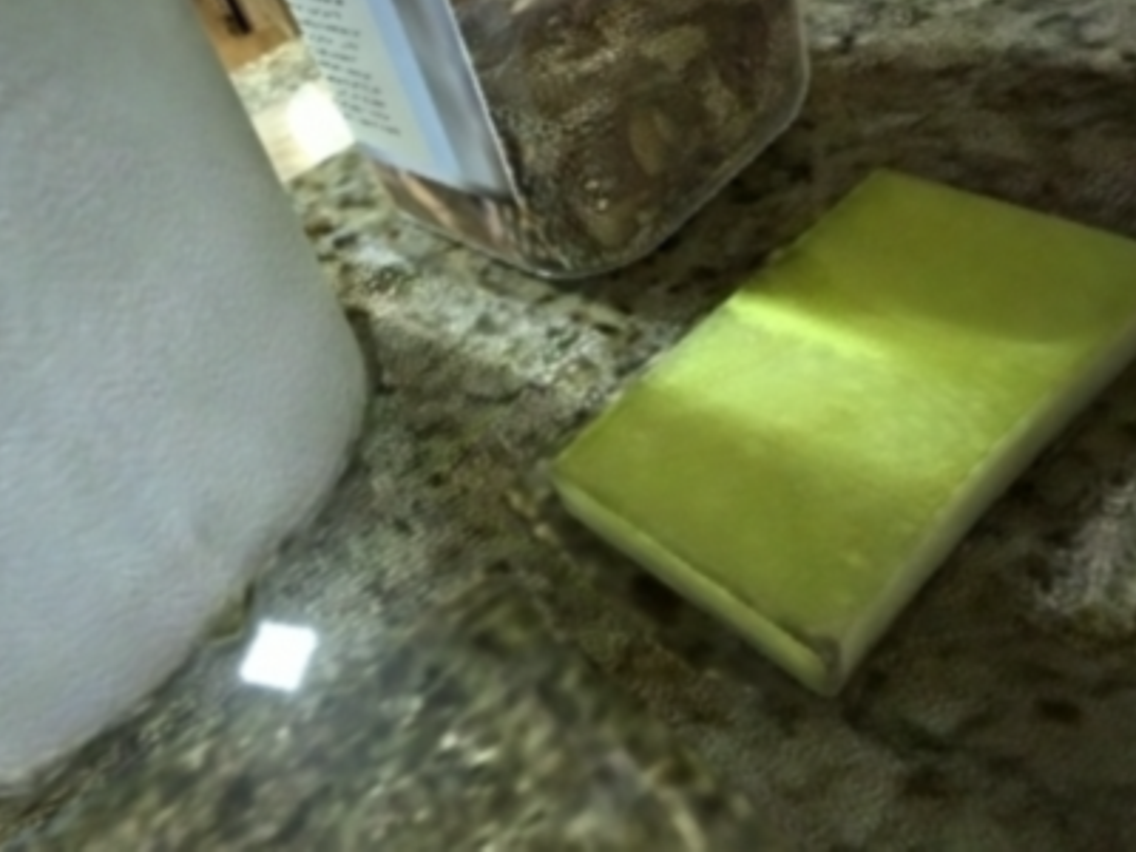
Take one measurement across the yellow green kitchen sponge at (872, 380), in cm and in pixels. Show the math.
True size ≈ 7.0 cm
Edges: (755, 276), (1000, 494)
Apparent size = √((1000 − 755)² + (494 − 276)²) = 328 px
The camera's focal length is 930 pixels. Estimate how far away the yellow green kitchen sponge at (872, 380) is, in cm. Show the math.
Distance = focal length × true size ÷ apparent size = 930 × 7.0 ÷ 328 = 19.8 cm
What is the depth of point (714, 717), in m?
0.173
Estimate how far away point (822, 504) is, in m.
0.176
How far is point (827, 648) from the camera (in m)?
0.159
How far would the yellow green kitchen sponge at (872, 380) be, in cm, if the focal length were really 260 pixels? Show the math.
Distance = focal length × true size ÷ apparent size = 260 × 7.0 ÷ 328 = 5.5 cm
